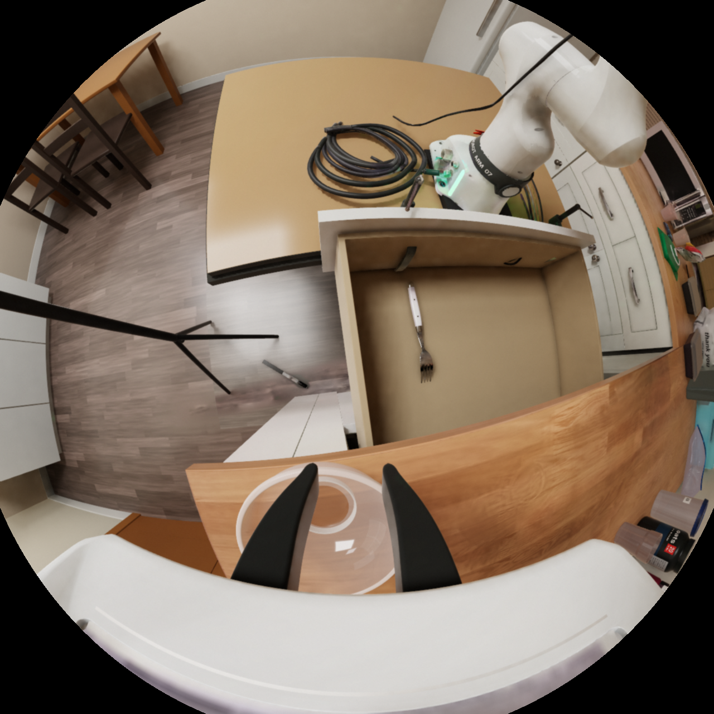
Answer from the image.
**I'd like the distance from the camera to the spot at pixel (398, 189). Answer in a sentence.**
The estimated depth of the spot at pixel (398, 189) from the camera is 17.0 inches.

**is the spot at pixel (520, 495) more distant from the lens than the spot at pixel (449, 81)
Return a boolean.**
False

**If I drew a straight line from the fork at pixel (417, 321) to the spot at pixel (398, 189), how long would it be? Answer in a sentence.**
The 3D distance between the fork at pixel (417, 321) and the spot at pixel (398, 189) comes to 10.2 inches.

**How much distance separates the camera from the fork at pixel (417, 321)? Answer in a sentence.**
The fork at pixel (417, 321) is at a depth of 19.7 inches.

**Tell me how far into the scene the spot at pixel (235, 515) sits, measured from the camera. Answer in a sentence.**
Measured from the camera, the spot at pixel (235, 515) is 10.4 inches away.

**Work out how far the spot at pixel (220, 487) is from the camera's viewpoint. Answer in a sentence.**
Looking through the camera, the spot at pixel (220, 487) is about 10.4 inches away.

**So how far away from us is the spot at pixel (487, 465) in this picture? Answer in a sentence.**
The distance from the camera to the spot at pixel (487, 465) is 11.9 inches.

**How far into the scene is the spot at pixel (462, 563), counting from the camera? Answer in a sentence.**
Looking through the camera, the spot at pixel (462, 563) is about 11.6 inches away.

